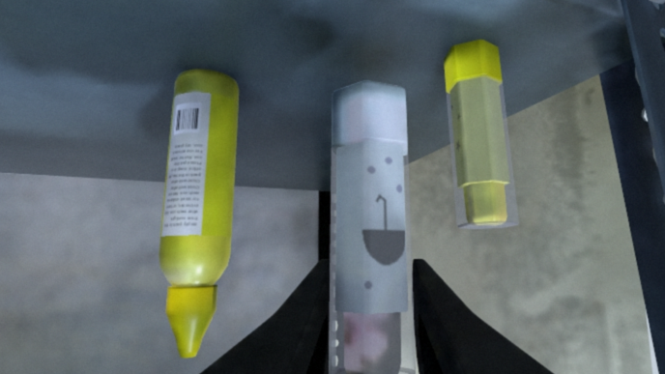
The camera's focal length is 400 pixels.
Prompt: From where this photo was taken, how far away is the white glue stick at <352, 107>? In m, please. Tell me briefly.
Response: Roughly 0.106 meters from the viewpoint.

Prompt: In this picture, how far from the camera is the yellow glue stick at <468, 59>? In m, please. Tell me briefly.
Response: 0.157 meters.

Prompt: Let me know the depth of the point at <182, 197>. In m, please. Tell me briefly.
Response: That's 0.171 meters.

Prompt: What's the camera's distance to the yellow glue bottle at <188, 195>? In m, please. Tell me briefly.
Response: About 0.171 meters.

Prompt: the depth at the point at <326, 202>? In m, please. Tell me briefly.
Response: The depth is 0.495 meters.

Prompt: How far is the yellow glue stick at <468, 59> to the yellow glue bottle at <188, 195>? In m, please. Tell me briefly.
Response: Looks like 0.128 meters.

